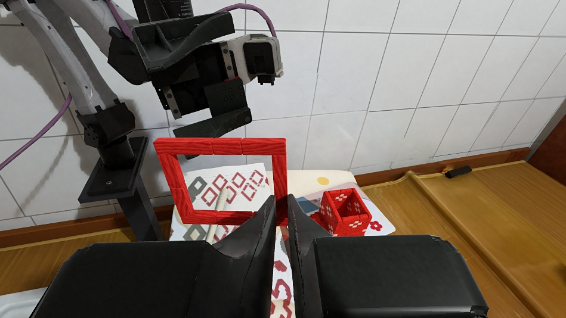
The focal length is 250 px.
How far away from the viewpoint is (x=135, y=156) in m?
0.606

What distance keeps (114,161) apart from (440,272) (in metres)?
0.666

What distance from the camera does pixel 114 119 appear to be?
51.0 cm

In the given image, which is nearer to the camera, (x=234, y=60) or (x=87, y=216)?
(x=234, y=60)

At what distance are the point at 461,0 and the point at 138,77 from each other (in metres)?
0.939

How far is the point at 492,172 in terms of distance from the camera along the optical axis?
48.56 inches

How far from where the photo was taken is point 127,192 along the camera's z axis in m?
0.531

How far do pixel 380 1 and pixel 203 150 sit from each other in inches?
30.68

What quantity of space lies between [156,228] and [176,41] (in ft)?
2.187

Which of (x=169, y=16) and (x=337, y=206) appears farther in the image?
(x=337, y=206)

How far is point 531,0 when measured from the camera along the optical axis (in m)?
0.814

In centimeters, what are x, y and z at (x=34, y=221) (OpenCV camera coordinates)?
(-77.3, 19.4, 79.0)

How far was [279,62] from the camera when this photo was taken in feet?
1.065

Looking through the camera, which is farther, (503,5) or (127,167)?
(503,5)

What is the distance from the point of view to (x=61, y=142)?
68.0 centimetres

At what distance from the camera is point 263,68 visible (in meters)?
0.334

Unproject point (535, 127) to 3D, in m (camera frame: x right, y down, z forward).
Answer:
(1.310, -0.166, 1.236)
